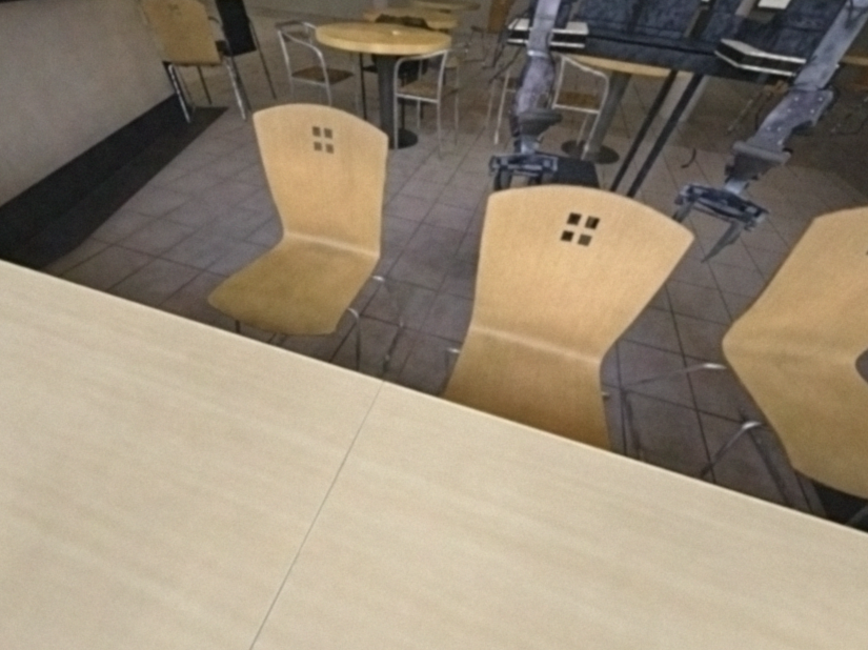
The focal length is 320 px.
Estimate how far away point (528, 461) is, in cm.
39.3
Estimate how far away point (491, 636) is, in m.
0.29
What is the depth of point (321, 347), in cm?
139.9
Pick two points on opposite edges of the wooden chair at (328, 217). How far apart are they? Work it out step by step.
Physical size ≈ 63.7 cm
Endpoints: (299, 335), (354, 115)
Size in pixels = √((354 - 299)² + (335 - 115)²) = 227 px
